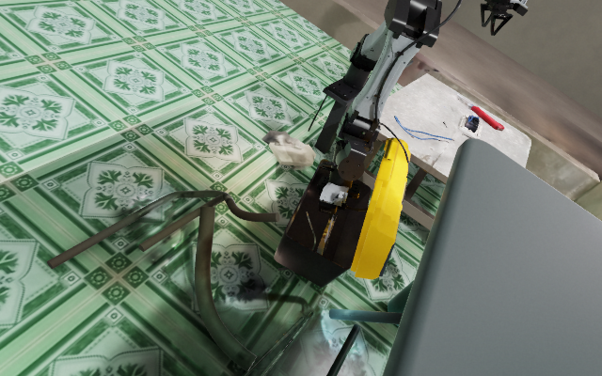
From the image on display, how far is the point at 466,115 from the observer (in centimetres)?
116.7

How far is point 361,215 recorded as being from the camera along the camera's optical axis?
2.968ft

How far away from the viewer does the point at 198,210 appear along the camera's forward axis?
695 mm

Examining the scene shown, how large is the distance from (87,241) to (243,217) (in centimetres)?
29.7

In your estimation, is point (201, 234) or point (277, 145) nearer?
point (201, 234)

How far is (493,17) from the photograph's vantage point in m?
1.217

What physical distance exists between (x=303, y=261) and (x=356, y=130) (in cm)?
31.6

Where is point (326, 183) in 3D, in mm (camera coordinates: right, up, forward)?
(63, 10, 858)

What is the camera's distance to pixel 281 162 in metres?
1.047

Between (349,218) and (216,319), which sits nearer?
(216,319)

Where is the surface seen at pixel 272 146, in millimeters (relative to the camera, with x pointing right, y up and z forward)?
(-88, 129, 1074)

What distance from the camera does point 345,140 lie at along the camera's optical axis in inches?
30.23

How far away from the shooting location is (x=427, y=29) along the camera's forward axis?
2.083 ft

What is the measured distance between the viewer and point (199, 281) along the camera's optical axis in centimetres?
66.0

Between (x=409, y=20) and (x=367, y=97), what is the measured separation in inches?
6.42

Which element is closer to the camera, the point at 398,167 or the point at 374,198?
the point at 374,198

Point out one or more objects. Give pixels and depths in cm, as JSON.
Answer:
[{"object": "red handled knife", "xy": [493, 123], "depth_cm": 118.2}, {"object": "electrical switch faceplate", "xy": [471, 126], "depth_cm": 108.4}]

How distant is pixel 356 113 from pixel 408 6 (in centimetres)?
21.9
